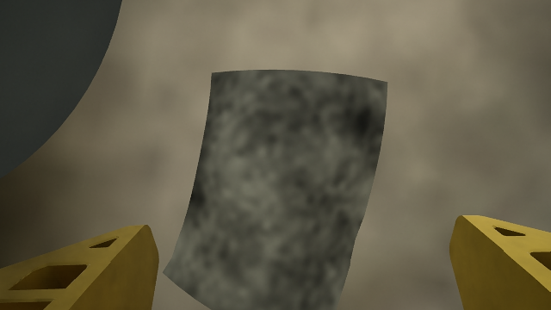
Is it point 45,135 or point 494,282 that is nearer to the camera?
point 494,282

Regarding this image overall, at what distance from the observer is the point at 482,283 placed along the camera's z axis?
0.272 feet

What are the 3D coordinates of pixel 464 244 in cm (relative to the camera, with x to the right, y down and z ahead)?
(4.6, 2.2, 9.1)

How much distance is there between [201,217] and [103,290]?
0.130ft

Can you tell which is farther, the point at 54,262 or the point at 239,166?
the point at 239,166

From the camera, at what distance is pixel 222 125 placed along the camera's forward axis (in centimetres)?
10.7

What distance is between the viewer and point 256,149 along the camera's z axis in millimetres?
102

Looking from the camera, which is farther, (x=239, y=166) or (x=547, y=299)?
(x=239, y=166)

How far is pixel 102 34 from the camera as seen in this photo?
110mm

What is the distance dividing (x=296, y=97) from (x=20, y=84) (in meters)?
0.07

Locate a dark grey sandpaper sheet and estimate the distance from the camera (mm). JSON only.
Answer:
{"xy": [272, 176], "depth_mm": 102}

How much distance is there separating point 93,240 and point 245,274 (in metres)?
0.04

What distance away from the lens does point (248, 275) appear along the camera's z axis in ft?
0.35

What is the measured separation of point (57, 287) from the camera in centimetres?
8.0

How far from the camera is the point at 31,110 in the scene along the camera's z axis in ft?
0.32

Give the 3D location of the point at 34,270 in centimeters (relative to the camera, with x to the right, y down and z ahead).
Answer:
(-4.8, 2.3, 7.5)

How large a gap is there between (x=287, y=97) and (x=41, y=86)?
0.06 metres

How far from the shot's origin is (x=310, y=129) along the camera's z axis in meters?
0.10
